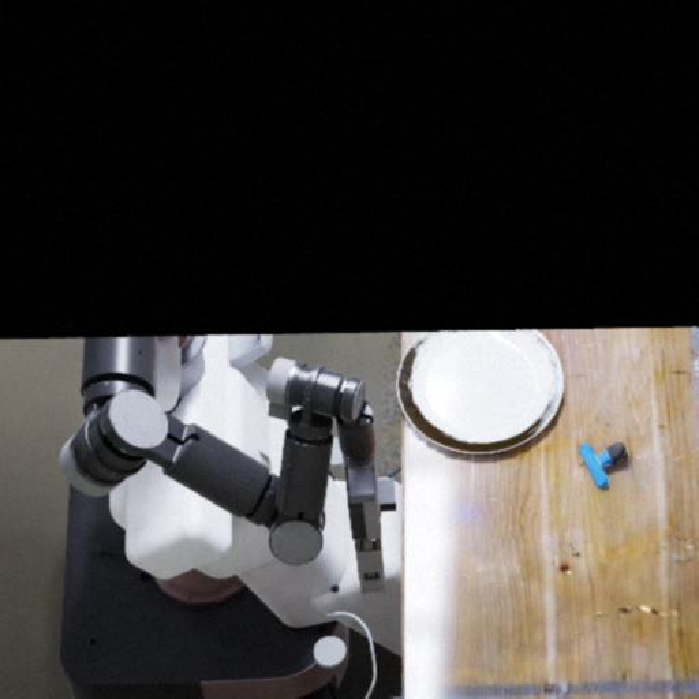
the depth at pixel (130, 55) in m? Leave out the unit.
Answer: 2.68
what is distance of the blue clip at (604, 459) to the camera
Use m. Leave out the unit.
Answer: 4.22
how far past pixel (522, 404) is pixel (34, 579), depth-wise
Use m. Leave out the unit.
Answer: 0.88
